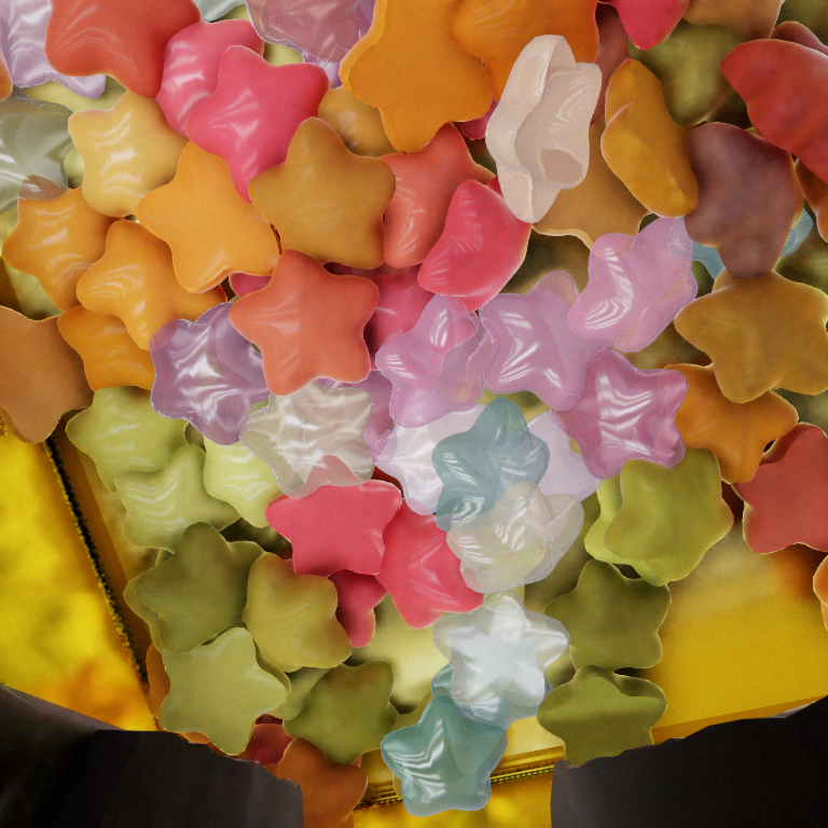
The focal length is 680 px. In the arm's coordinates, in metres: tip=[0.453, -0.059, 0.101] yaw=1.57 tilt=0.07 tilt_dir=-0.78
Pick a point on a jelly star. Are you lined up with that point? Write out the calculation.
Jelly star: at (527, 645)
Where the gripper would land: (429, 624)
Error right in the image ≈ 0.015 m
Error up in the image ≈ -0.002 m
Image right, in the arm's axes = (cos(yaw), sin(yaw)) = (cos(1.57), sin(1.57)) = (0.001, 1.000)
Image up, in the arm's axes = (-sin(yaw), cos(yaw)) = (-1.000, 0.001)
Move = error right * image right + error up * image up = 0.015 * (0.001, 1.000) + (-0.002) * (-1.000, 0.001) = (0.002, 0.015) m
Target = tip + move = (0.453, -0.059) + (0.002, 0.015) = (0.455, -0.044) m
Length of the move = sqrt(0.002^2 + 0.015^2) = 0.015 m
Lined up (within 0.02 m)? 0.015 < 0.02, so yes
